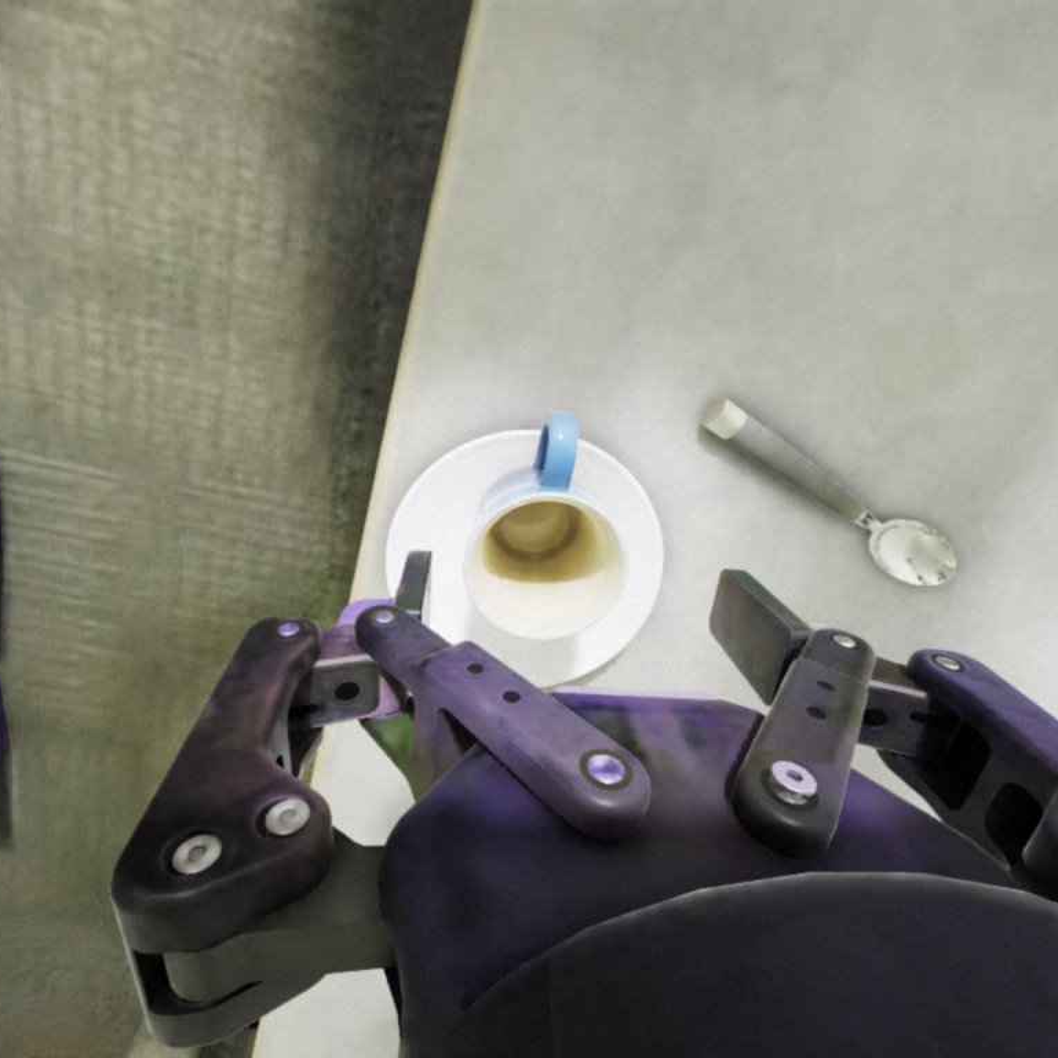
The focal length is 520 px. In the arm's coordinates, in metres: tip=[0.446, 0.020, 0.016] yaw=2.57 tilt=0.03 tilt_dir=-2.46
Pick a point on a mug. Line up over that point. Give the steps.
Mug: at (559, 557)
Where the gripper would land: (537, 498)
Offset right in the image ≈ 0.013 m
Offset up in the image ≈ -0.028 m
Image right, in the arm's axes = (cos(yaw), sin(yaw)) = (cos(2.57), sin(2.57)) = (-0.841, 0.541)
Image up, in the arm's axes = (-sin(yaw), cos(yaw)) = (-0.541, -0.841)
Move = offset right × image right + offset up × image up = 0.013 × (-0.841, 0.541) + (-0.028) × (-0.541, -0.841) = (0.004, 0.031) m
New position = tip + move = (0.446, 0.020) + (0.004, 0.031) = (0.450, 0.051) m
Distance to move = √(0.004² + 0.031²) = 0.031 m
Lined up before moving (within 0.02 m)? 0.031 ≥ 0.02, so no
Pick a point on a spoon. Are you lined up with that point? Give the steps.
Spoon: at (907, 551)
Where the gripper would land: (537, 498)
Offset right in the image ≈ 0.205 m
Offset up in the image ≈ -0.024 m
Image right, in the arm's axes = (cos(yaw), sin(yaw)) = (cos(2.57), sin(2.57)) = (-0.841, 0.541)
Image up, in the arm's axes = (-sin(yaw), cos(yaw)) = (-0.541, -0.841)
Move = offset right × image right + offset up × image up = 0.205 × (-0.841, 0.541) + (-0.024) × (-0.541, -0.841) = (-0.159, 0.131) m
New position = tip + move = (0.446, 0.020) + (-0.159, 0.131) = (0.287, 0.151) m
Distance to move = √((-0.159)² + 0.131²) = 0.206 m
Lined up (within 0.02 m)? 0.206 ≥ 0.02, so no
